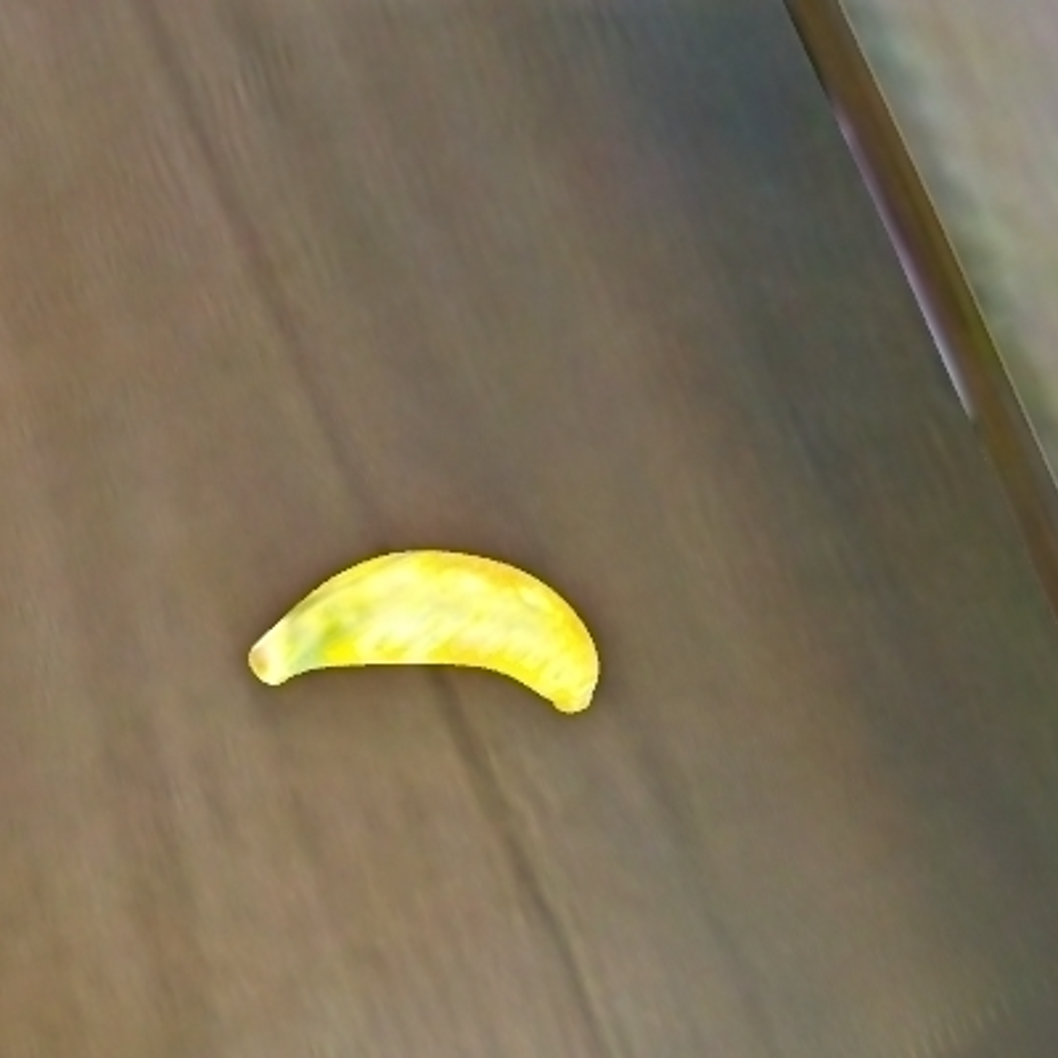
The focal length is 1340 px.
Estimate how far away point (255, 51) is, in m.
0.321
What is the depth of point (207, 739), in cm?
29.3
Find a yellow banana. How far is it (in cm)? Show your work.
Position in the image: (493, 609)
Edges: (288, 611), (591, 639)
Apparent size = sqrt((591 - 288)^2 + (639 - 611)^2) = 304 px
True size: about 6.5 cm
Distance from the camera = focal length * true size / apparent size = 1340 * 6.5 / 304 = 28.7 cm
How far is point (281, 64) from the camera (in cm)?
32.0
